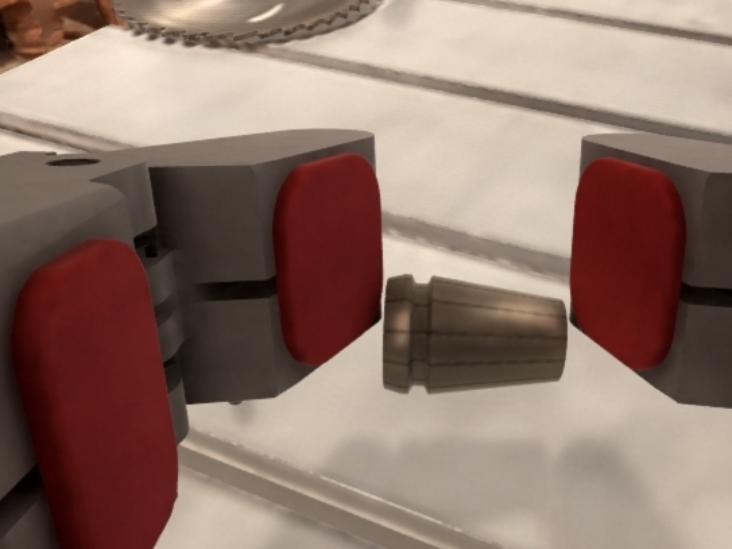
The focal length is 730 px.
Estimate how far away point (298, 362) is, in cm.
11.3
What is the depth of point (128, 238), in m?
0.073
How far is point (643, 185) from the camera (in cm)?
10.7
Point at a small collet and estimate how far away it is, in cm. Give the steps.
Pixel: (531, 335)
Edge pixels: (383, 332), (567, 341)
Span in the image = √((567 - 383)² + (341 - 332)²) = 184 px
True span ≈ 3.4 cm
Distance = focal length · true span / span in the image = 730 · 3.4 / 184 = 13.5 cm
